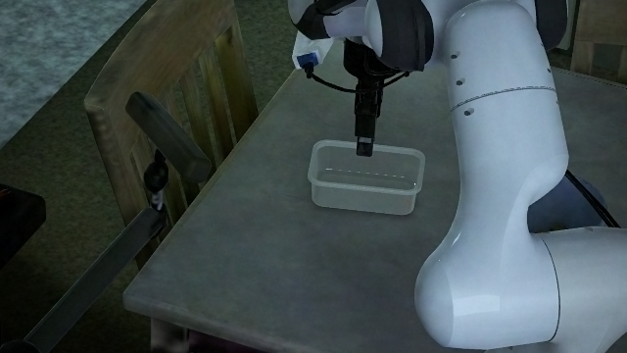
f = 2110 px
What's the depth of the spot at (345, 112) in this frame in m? 3.02 m
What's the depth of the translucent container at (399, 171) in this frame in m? 2.89 m
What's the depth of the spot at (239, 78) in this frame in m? 3.14 m
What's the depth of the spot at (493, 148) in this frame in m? 2.11 m
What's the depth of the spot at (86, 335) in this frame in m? 3.75 m
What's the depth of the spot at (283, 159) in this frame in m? 2.92 m
